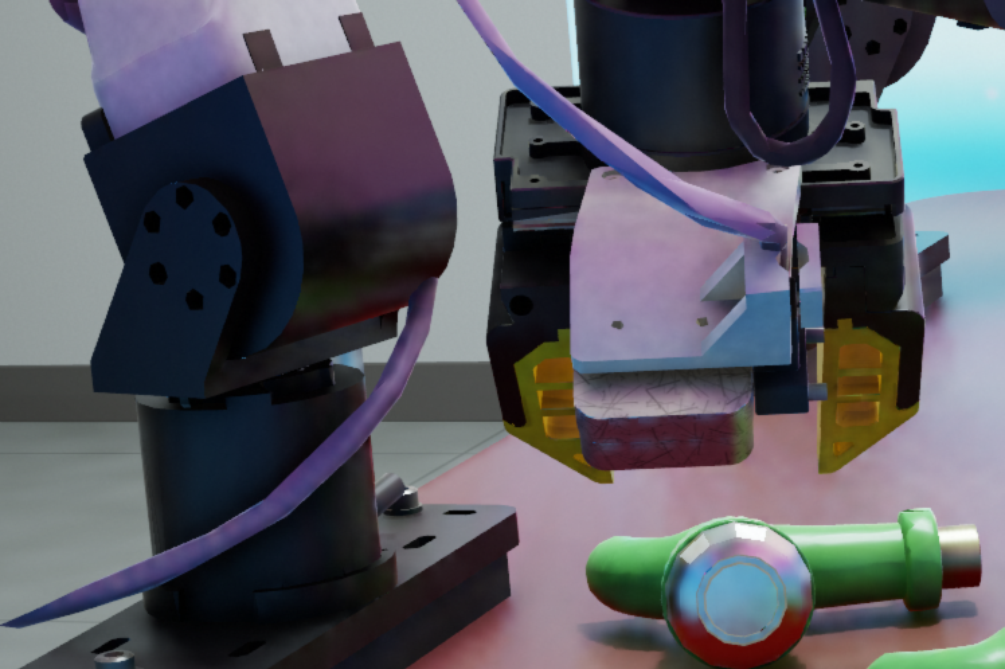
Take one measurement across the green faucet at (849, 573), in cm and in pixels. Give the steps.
True size ≈ 10.0 cm
Edges: (626, 613), (980, 550)
Size in the image = √((980 − 626)² + (613 − 550)²) = 360 px
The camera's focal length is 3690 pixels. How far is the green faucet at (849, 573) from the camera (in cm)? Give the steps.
Distance from the camera = focal length × true size / size in the image = 3690 × 10.0 / 360 = 102.5 cm
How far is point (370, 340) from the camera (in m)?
1.015
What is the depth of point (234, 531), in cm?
97.0
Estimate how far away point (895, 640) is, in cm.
101.0
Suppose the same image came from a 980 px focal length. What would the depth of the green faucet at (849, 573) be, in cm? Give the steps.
Distance from the camera = focal length × true size / size in the image = 980 × 10.0 / 360 = 27.2 cm
